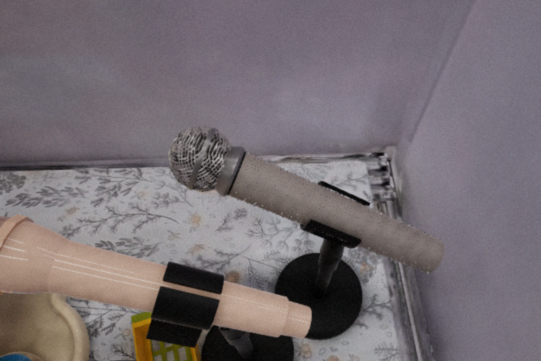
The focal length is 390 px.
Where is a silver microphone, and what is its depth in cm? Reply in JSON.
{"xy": [207, 148], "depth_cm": 26.5}
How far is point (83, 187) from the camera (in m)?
0.573
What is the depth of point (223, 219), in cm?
56.4
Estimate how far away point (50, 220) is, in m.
0.545
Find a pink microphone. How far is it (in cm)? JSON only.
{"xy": [26, 265], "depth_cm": 22.8}
